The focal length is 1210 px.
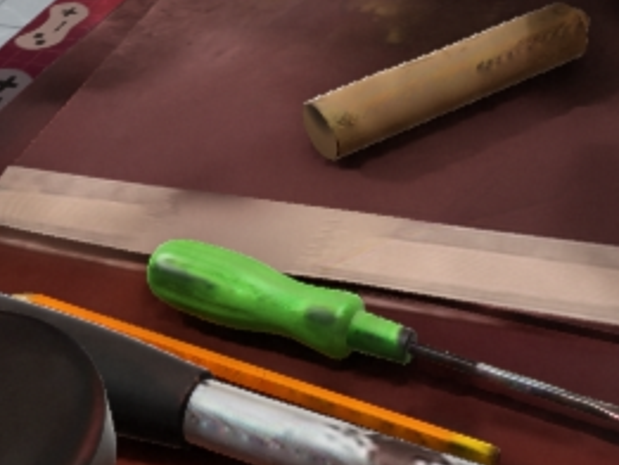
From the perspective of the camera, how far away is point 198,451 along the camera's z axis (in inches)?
13.52

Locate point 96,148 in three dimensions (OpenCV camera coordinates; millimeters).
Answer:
(-81, -32, 455)

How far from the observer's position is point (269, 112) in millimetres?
467

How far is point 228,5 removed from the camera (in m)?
0.54

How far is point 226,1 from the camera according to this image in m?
0.55

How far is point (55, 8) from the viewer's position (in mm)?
594

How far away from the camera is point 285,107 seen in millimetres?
469

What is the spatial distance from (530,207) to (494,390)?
0.08m

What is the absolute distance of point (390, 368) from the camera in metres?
0.36

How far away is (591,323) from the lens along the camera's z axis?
36.8 centimetres

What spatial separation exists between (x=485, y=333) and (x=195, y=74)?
0.599 ft

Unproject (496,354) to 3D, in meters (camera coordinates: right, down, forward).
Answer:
(0.055, 0.036, 0.367)
